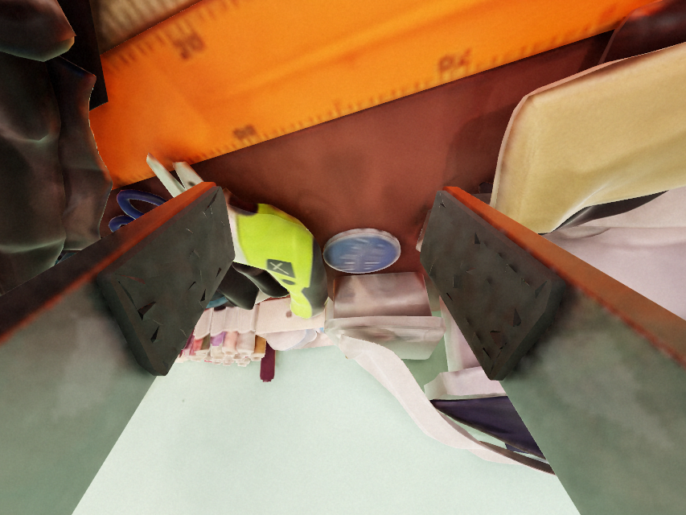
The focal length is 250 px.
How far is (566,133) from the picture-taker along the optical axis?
0.08 m

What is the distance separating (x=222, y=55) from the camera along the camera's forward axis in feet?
0.32

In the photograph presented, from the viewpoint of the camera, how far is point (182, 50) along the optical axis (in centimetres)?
9.4

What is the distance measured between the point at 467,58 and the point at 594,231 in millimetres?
174

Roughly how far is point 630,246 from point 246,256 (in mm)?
279

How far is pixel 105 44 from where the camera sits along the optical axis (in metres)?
0.09

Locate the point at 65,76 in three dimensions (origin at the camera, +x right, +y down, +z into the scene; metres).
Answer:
(-0.093, -0.060, 0.074)

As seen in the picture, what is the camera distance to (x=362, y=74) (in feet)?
0.35

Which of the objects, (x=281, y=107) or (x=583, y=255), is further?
(x=583, y=255)

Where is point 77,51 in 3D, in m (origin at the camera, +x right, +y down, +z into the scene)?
(-0.105, -0.080, 0.088)

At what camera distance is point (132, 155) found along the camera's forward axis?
0.436 ft

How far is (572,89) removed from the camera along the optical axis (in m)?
0.08

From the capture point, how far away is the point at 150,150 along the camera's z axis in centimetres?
13.1

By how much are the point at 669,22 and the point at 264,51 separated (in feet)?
0.46

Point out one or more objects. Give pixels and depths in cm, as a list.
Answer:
- lime green electric cutter (282, 242): 17.5 cm
- pale fabric strip (404, 387): 22.3 cm
- round blue case (362, 243): 21.7 cm

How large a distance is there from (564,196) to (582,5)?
0.222 feet

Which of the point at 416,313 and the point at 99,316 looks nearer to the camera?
the point at 99,316

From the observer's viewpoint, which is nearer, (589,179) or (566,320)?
(566,320)
